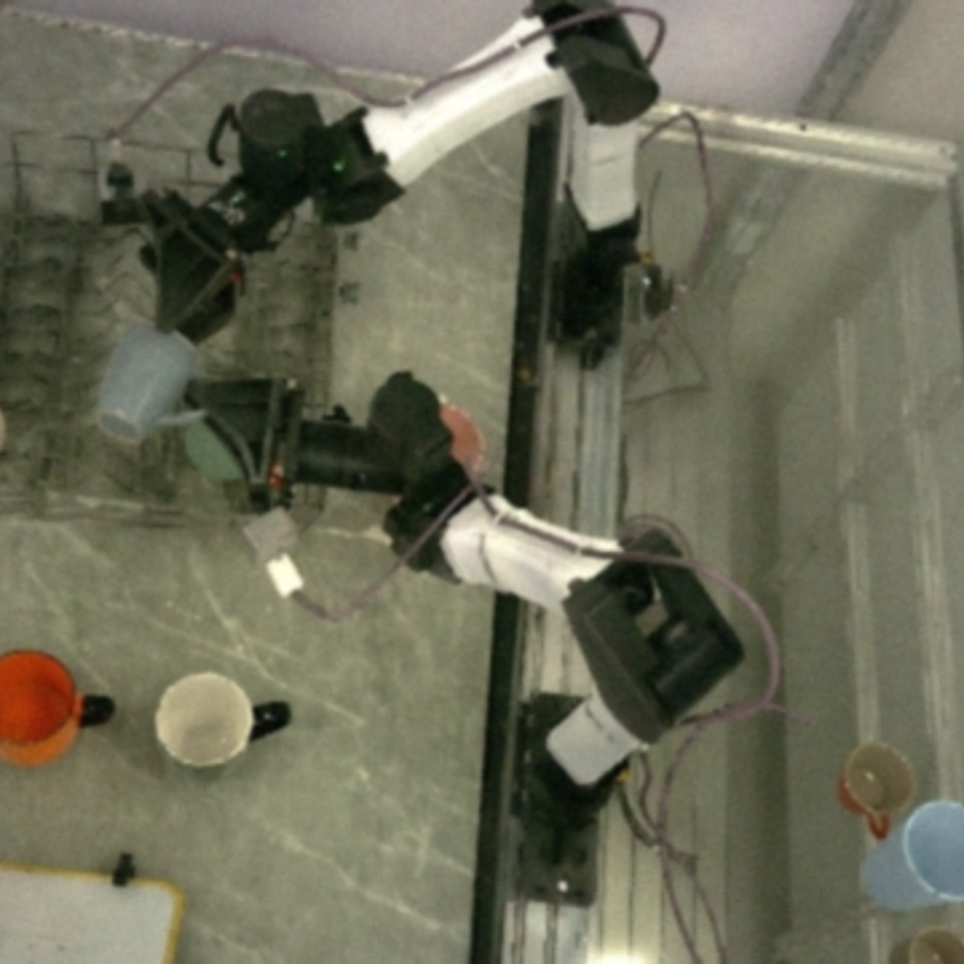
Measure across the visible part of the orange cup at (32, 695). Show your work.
Actual size ≈ 10.4 cm
Edge pixels: (4, 653), (68, 746)
Size in the image = √((68 − 4)² + (746 − 653)²) = 113 px
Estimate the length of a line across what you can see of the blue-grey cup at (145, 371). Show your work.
Actual size ≈ 9.1 cm
Edge pixels: (139, 321), (153, 427)
Size in the image = √((153 − 139)² + (427 − 321)²) = 107 px
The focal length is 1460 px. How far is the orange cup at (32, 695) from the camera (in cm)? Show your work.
Distance from the camera = focal length × actual size ÷ size in the image = 1460 × 10.4 ÷ 113 = 134.4 cm
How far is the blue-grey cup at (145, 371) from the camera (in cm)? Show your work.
Distance from the camera = focal length × actual size ÷ size in the image = 1460 × 9.1 ÷ 107 = 124.2 cm
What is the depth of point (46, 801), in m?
1.337
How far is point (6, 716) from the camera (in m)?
1.357
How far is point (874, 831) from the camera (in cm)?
141.8
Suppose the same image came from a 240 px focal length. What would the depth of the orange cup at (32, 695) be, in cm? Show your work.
Distance from the camera = focal length × actual size ÷ size in the image = 240 × 10.4 ÷ 113 = 22.1 cm
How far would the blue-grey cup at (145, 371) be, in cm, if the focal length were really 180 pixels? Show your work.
Distance from the camera = focal length × actual size ÷ size in the image = 180 × 9.1 ÷ 107 = 15.3 cm
